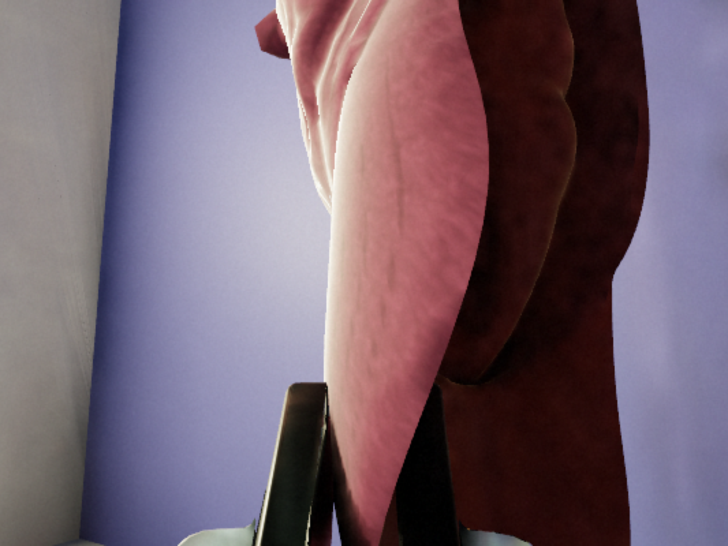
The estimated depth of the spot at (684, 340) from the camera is 0.617 m.
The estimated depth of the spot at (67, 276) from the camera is 1.088 m.
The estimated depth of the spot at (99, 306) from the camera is 1.130 m.
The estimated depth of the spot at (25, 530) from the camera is 1.006 m.
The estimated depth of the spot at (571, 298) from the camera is 0.226 m.
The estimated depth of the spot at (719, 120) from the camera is 0.624 m.
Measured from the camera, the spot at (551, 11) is 0.210 m away.
